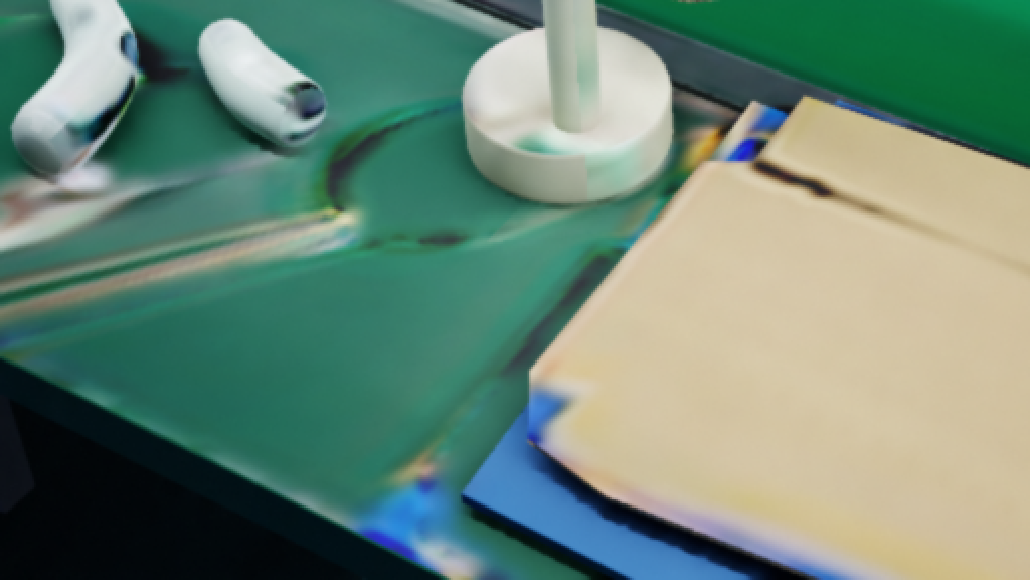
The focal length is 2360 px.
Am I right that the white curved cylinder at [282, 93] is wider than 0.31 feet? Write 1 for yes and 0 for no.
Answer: 0
